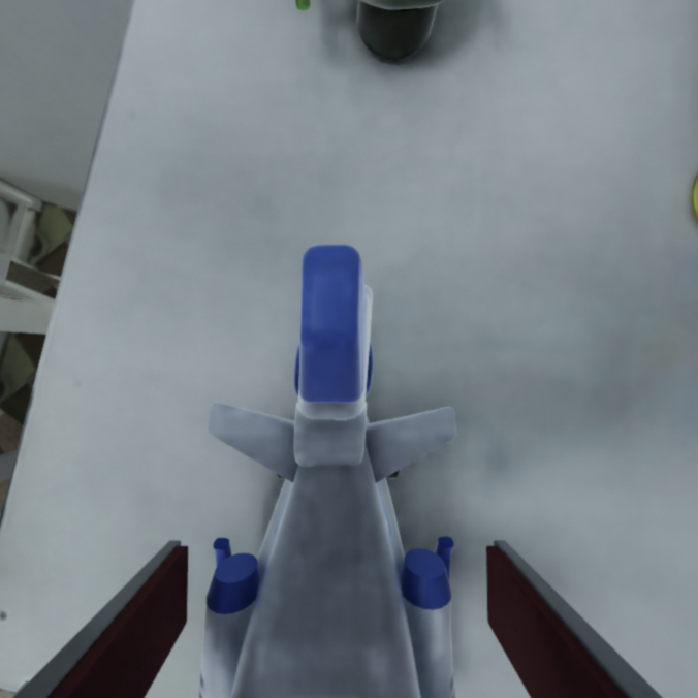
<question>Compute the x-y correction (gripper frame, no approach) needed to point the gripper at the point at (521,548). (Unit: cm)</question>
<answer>9.1 cm to the right; 2.5 cm down.</answer>
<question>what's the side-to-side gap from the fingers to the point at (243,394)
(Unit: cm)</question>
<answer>4.7 cm to the left.</answer>
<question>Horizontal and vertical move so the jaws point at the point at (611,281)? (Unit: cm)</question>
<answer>13.9 cm to the right; 10.8 cm up.</answer>
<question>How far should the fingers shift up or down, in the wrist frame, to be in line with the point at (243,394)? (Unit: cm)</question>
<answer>5.0 cm up.</answer>
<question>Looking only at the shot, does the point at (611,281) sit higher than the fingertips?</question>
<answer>Yes.</answer>
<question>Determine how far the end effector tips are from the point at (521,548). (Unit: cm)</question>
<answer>Roughly 10.7 cm.</answer>
